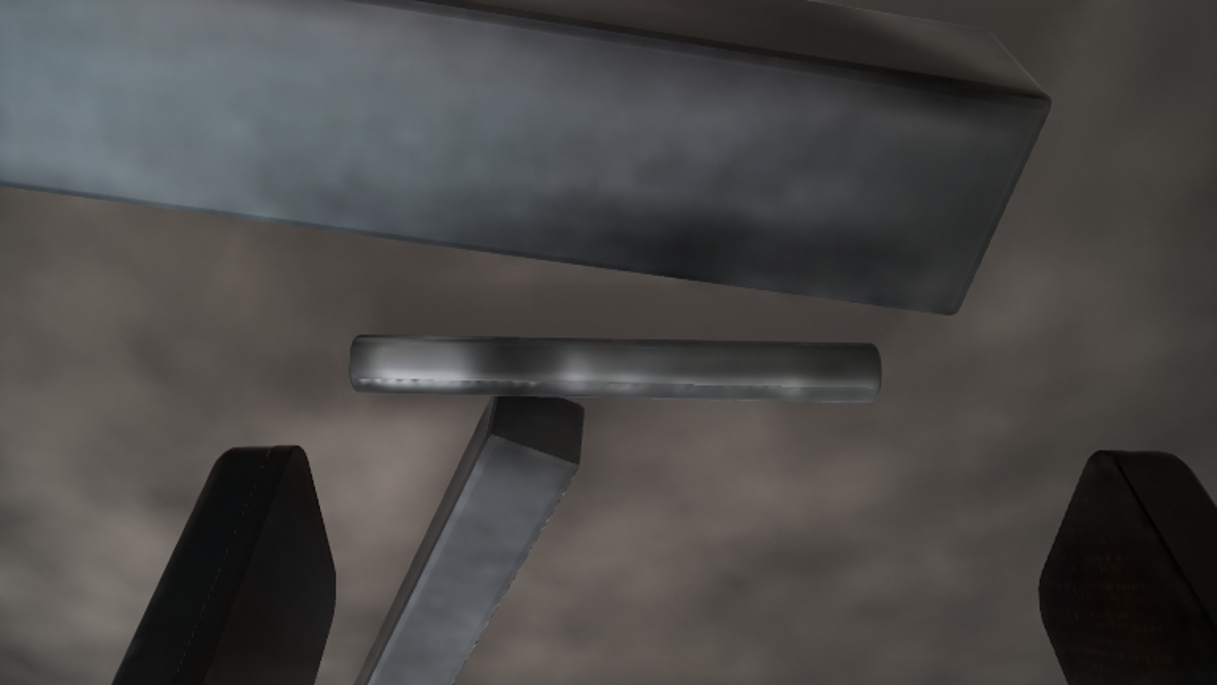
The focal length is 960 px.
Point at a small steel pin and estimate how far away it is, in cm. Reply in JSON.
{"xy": [449, 362], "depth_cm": 9.9}
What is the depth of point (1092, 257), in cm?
9.9
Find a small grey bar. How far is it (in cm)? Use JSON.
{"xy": [469, 546], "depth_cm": 11.0}
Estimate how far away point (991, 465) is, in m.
0.12
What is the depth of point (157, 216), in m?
0.10
